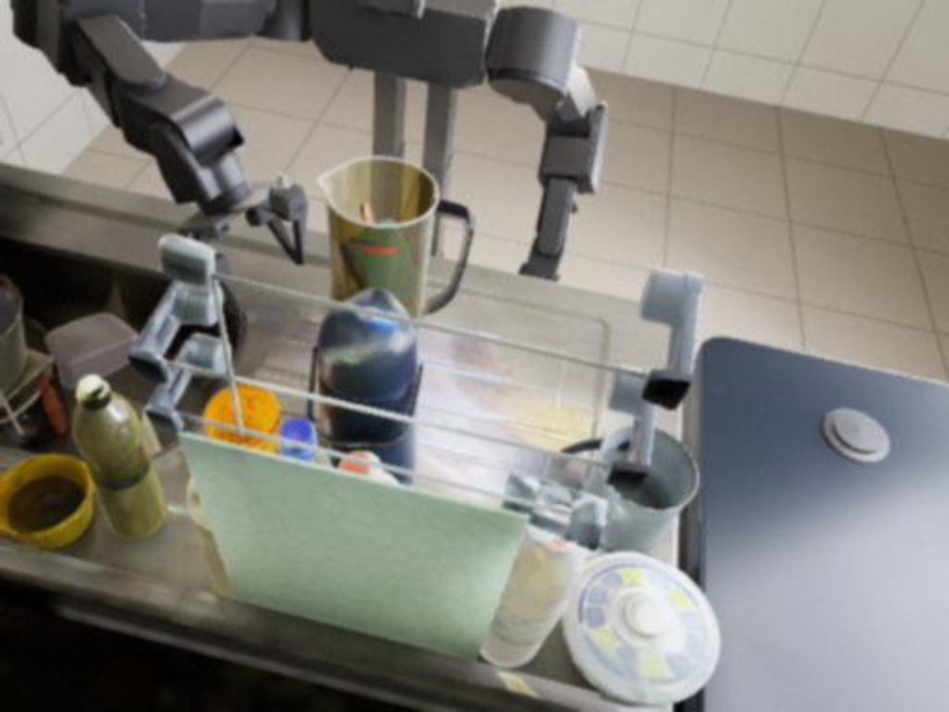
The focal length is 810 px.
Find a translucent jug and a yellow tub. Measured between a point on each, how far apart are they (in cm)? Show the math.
Translucent jug: pixel (356, 253), depth ≈ 97.5 cm
Yellow tub: pixel (80, 475), depth ≈ 89.2 cm
Gap in the image plane ≈ 38.9 cm
Depth gap = 97.5 − 89.2 = 8.3 cm
Straight-line distance = √(gap in the image plane² + depth gap²) = √(38.9² + 8.3²) = 39.8 cm
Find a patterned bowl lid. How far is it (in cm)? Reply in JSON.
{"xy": [645, 659], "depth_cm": 78.6}
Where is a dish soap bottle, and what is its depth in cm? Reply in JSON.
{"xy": [99, 419], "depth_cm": 74.6}
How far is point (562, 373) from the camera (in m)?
1.130
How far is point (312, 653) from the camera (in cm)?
77.2
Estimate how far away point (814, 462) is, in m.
1.045
